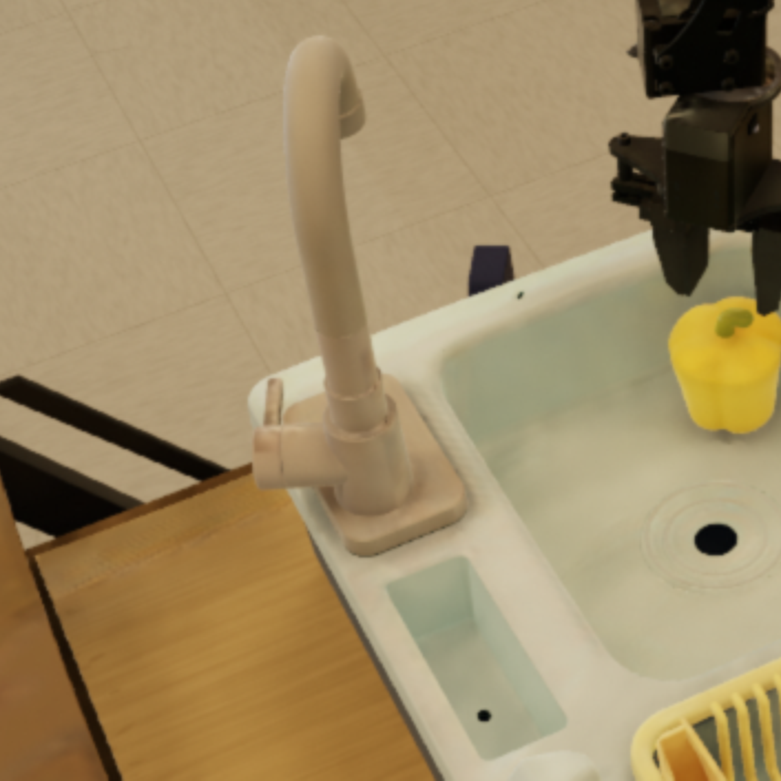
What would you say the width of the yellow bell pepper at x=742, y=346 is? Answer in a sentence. The span of the yellow bell pepper at x=742, y=346 from edge to edge is 45 mm.
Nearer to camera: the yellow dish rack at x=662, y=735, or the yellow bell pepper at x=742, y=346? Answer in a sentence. In the comparison between the yellow dish rack at x=662, y=735 and the yellow bell pepper at x=742, y=346, the closer to the camera is the yellow dish rack.
